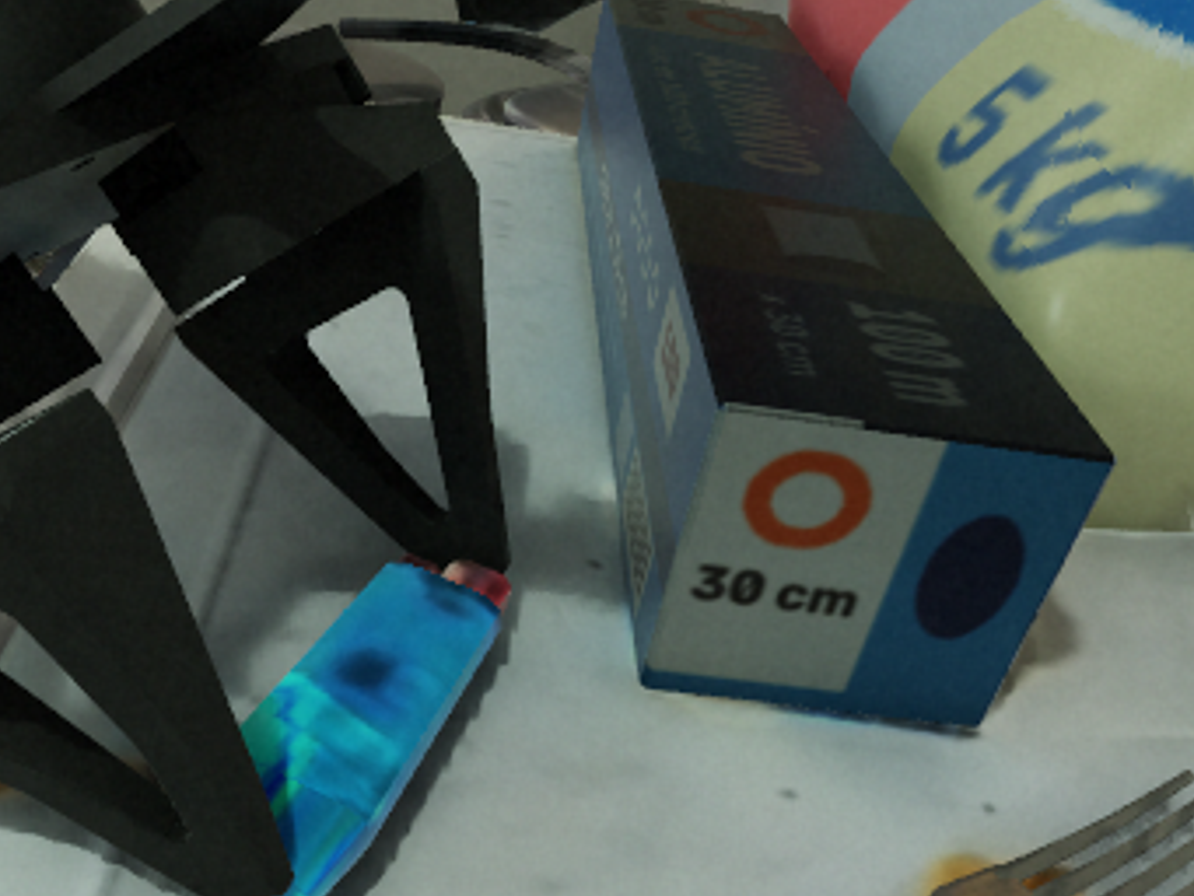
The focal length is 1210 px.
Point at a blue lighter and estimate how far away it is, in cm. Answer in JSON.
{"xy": [334, 806], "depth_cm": 18.2}
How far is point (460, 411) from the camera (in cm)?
22.6
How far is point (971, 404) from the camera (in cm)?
21.6
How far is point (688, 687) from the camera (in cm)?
23.7
